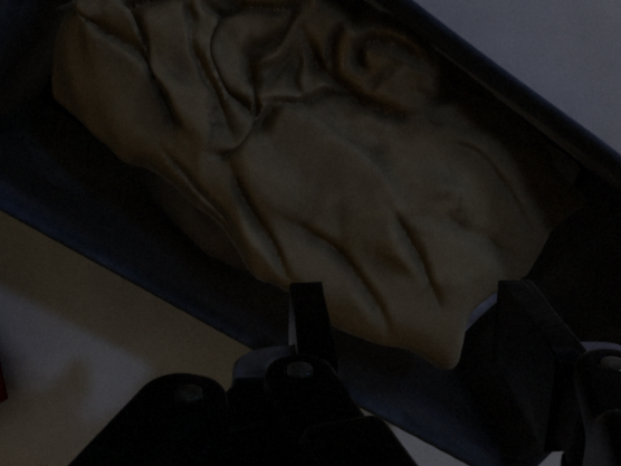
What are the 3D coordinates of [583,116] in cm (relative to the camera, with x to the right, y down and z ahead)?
(15.3, -6.5, 40.9)

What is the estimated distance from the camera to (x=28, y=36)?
11.43 inches

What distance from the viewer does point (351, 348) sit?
0.358 meters

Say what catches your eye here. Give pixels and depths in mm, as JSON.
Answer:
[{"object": "beige cloth", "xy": [426, 178], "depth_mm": 282}]

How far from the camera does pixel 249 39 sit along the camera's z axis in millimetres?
271

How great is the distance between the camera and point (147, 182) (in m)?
0.367

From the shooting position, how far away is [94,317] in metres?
0.431

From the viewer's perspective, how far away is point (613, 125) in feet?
1.351

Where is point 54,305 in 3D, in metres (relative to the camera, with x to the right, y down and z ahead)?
(-0.151, 0.043, 0.427)

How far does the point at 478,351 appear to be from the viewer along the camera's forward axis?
41.4 centimetres

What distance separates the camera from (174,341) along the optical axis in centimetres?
43.9
